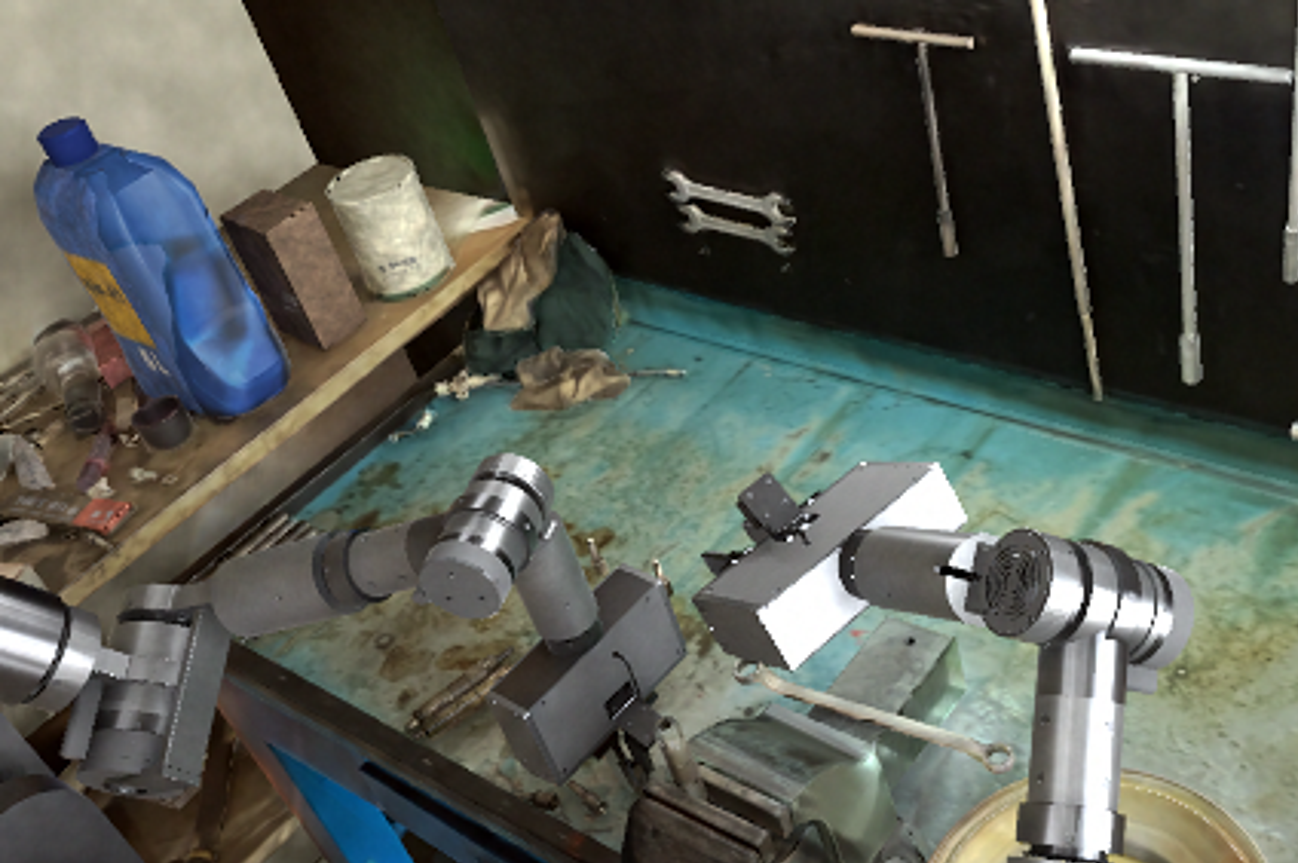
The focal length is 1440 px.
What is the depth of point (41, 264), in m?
1.698
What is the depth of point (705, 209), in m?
1.504
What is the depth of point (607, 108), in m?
1.493
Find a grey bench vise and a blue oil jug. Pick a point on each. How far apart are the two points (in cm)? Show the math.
Grey bench vise: pixel (757, 784), depth: about 93.1 cm
Blue oil jug: pixel (151, 227), depth: about 139.9 cm
Difference across the image: about 74.5 cm
Depth difference = 139.9 - 93.1 = 46.8 cm
Total distance = sqrt(difference across the image^2 + depth difference^2) = sqrt(74.5^2 + 46.8^2) = 88.0 cm
